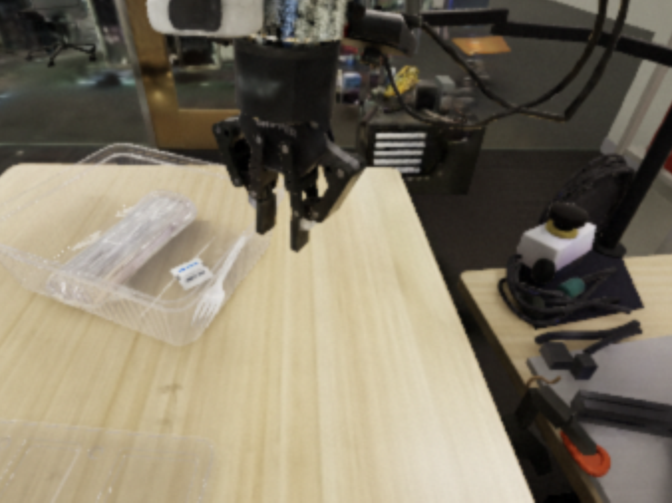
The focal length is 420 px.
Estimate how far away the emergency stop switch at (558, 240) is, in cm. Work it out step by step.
Physical span ≈ 12.8 cm
Edges: (524, 276), (587, 212)
Span in the image = sqrt((587 - 524)^2 + (276 - 212)^2) = 90 px
Depth = focal length * physical span / span in the image = 420 * 12.8 / 90 = 59.7 cm
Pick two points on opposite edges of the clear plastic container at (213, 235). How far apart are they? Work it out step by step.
Physical span ≈ 28.8 cm
Edges: (28, 190), (248, 274)
Span in the image = sqrt((248 - 28)^2 + (274 - 190)^2) = 235 px
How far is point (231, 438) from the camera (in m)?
0.362
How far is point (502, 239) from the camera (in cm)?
207.2
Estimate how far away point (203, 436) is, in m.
0.362
